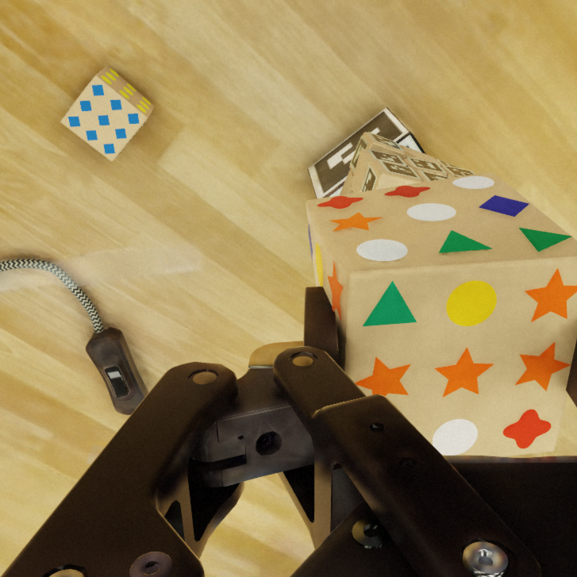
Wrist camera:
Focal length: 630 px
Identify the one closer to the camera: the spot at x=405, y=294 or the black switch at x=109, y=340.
Between the spot at x=405, y=294 and the black switch at x=109, y=340, the one that comes first in depth is the spot at x=405, y=294.

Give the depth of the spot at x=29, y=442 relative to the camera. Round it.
The depth of the spot at x=29, y=442 is 44 centimeters.

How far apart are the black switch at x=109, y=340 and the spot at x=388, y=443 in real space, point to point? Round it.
The black switch at x=109, y=340 and the spot at x=388, y=443 are 32 centimeters apart.

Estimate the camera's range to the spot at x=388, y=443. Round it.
From the look of it, the spot at x=388, y=443 is 9 centimeters from the camera.

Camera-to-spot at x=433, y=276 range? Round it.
The distance from the camera to the spot at x=433, y=276 is 13 centimeters.

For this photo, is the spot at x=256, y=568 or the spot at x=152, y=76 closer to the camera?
Of the two, the spot at x=256, y=568 and the spot at x=152, y=76, the one nearest the camera is the spot at x=152, y=76.

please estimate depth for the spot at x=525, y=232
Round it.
From the look of it, the spot at x=525, y=232 is 14 centimeters from the camera.

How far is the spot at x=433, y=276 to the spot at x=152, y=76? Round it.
The spot at x=433, y=276 and the spot at x=152, y=76 are 25 centimeters apart.

